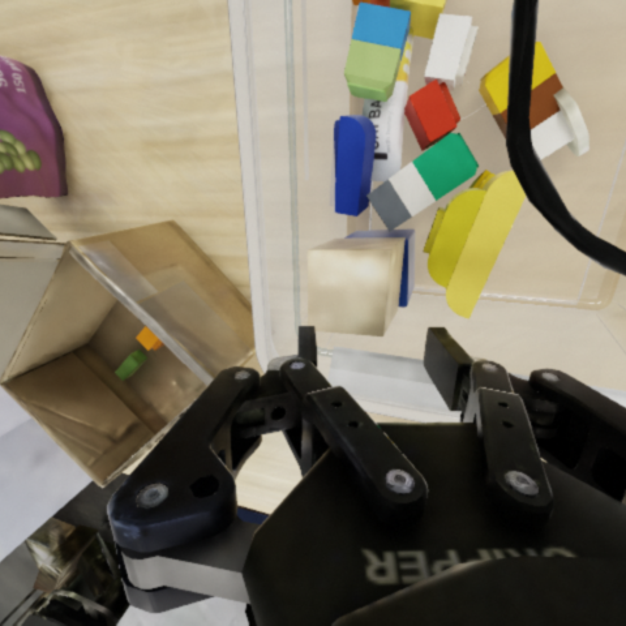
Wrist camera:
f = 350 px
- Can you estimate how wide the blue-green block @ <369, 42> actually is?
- 34 mm
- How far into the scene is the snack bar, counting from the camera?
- 249 mm
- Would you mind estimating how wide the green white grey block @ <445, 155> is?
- 32 mm
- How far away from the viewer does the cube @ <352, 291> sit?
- 213 mm
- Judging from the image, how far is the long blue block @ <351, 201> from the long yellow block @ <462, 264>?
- 91 mm
